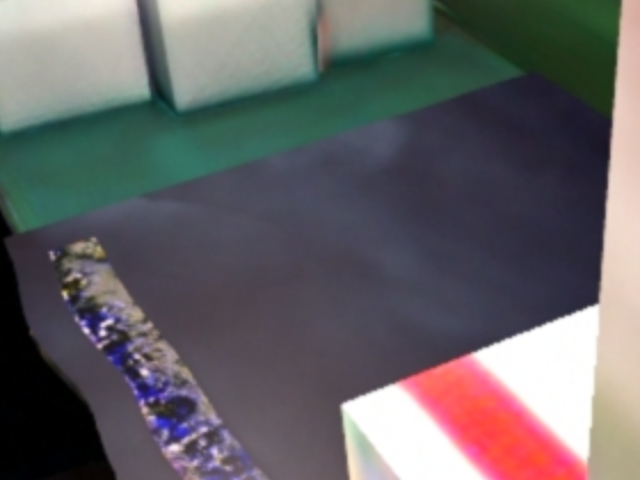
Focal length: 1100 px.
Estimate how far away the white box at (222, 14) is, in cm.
91.4
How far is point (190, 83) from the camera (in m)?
0.92
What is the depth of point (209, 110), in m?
0.94
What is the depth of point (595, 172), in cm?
83.5
